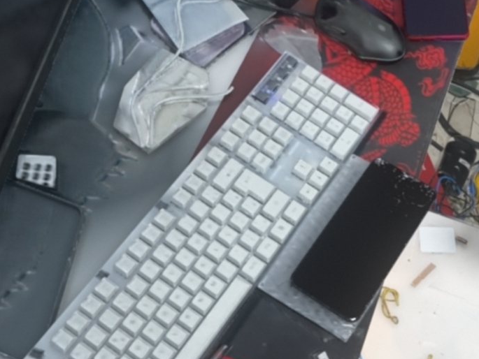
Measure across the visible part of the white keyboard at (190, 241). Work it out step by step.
True size ≈ 13.1 cm
Edges: (150, 210), (252, 291)
Size in pixels = √((252 − 150)² + (291 − 210)²) = 130 px
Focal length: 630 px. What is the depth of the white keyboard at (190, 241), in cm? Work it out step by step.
Depth = focal length × true size / size in pixels = 630 × 13.1 / 130 = 63.5 cm
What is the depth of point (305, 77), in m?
0.69
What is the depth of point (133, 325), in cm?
57.0
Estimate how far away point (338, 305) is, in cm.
58.2
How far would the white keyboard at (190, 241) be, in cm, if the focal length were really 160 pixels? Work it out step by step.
Depth = focal length × true size / size in pixels = 160 × 13.1 / 130 = 16.1 cm
